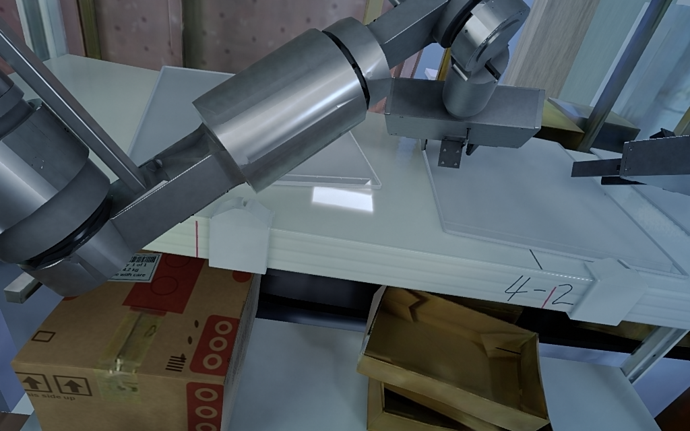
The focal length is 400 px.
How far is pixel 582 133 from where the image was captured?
0.99m

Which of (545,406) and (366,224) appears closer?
(366,224)

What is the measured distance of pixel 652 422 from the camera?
102.7 centimetres

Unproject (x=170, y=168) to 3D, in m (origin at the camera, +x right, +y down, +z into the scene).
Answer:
(-0.113, -0.030, 0.261)

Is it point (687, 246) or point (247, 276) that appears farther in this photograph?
point (247, 276)

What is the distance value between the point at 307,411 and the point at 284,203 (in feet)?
2.03

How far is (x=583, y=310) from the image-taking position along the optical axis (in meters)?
0.45

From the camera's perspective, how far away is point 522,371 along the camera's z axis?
0.95 meters

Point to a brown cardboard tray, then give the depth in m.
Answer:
[432,349], 0.922 m

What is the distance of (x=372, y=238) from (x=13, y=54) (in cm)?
31.3

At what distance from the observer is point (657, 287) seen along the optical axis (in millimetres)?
446

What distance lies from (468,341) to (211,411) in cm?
62.9

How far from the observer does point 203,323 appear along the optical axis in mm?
646

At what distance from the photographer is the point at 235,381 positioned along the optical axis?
29.45 inches

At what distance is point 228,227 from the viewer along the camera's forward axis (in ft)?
1.28

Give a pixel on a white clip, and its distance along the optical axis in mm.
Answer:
(612,274), 425 mm

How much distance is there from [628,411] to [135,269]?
4.005ft

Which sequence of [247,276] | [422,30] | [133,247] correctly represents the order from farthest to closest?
1. [247,276]
2. [422,30]
3. [133,247]

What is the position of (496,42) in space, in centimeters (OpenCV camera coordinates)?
(10.9, -12.4, 28.9)
